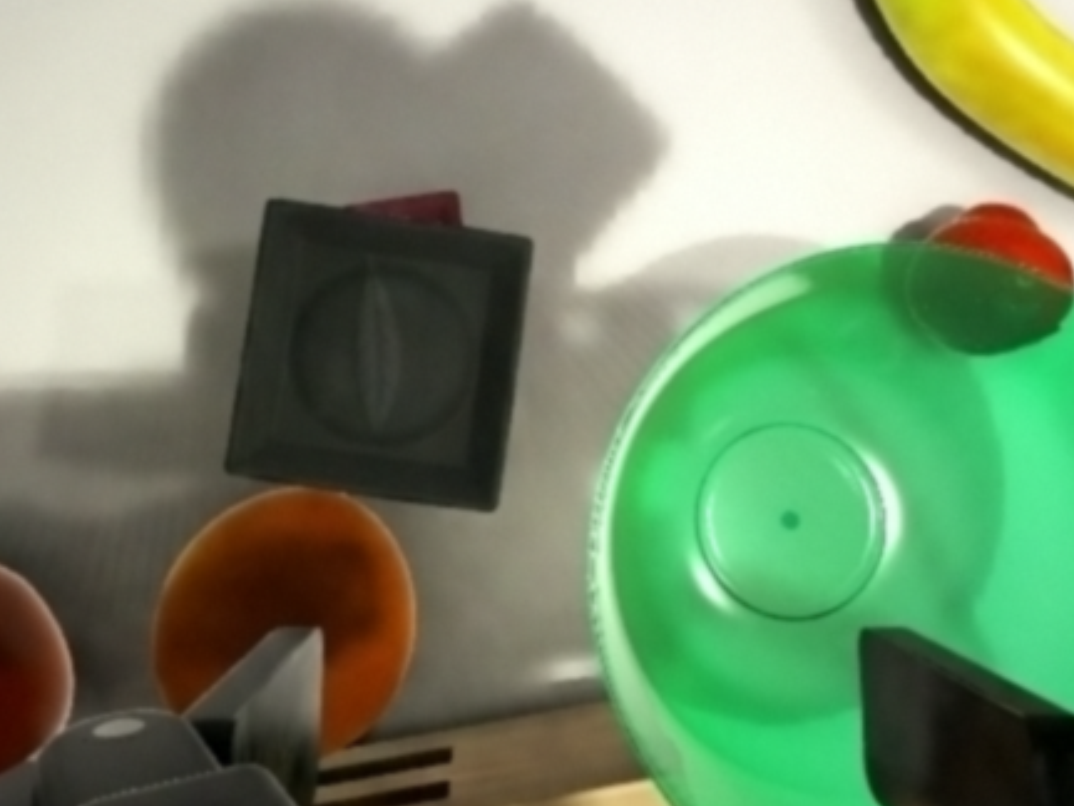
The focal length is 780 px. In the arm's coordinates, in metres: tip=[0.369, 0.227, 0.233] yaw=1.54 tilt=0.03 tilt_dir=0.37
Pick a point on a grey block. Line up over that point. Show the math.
Grey block: at (366, 329)
Going straight down, the gripper lands at: (532, 527)
Error right in the picture ≈ -0.039 m
Error up in the picture ≈ 0.057 m
Picture right, in the arm's axes = (cos(yaw), sin(yaw)) = (cos(1.54), sin(1.54)) = (0.031, 1.000)
Picture up, in the arm's axes = (-sin(yaw), cos(yaw)) = (-1.000, 0.031)
Move = error right × picture right + error up × picture up = -0.039 × (0.031, 1.000) + 0.057 × (-1.000, 0.031) = (-0.058, -0.037) m
New position = tip + move = (0.369, 0.227) + (-0.058, -0.037) = (0.311, 0.190) m
Distance to move = √((-0.058)² + (-0.037)²) = 0.069 m
Lined up before moving (within 0.02 m)? 0.069 ≥ 0.02, so no
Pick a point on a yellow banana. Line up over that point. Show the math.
Yellow banana: at (1003, 88)
Going straight down, the gripper lands at: (532, 527)
Error right in the picture ≈ 0.149 m
Error up in the picture ≈ 0.140 m
Picture right, in the arm's axes = (cos(yaw), sin(yaw)) = (cos(1.54), sin(1.54)) = (0.031, 1.000)
Picture up, in the arm's axes = (-sin(yaw), cos(yaw)) = (-1.000, 0.031)
Move = error right × picture right + error up × picture up = 0.149 × (0.031, 1.000) + 0.140 × (-1.000, 0.031) = (-0.135, 0.153) m
New position = tip + move = (0.369, 0.227) + (-0.135, 0.153) = (0.234, 0.380) m
Distance to move = √((-0.135)² + 0.153²) = 0.204 m
Lined up before moving (within 0.02 m)? 0.204 ≥ 0.02, so no
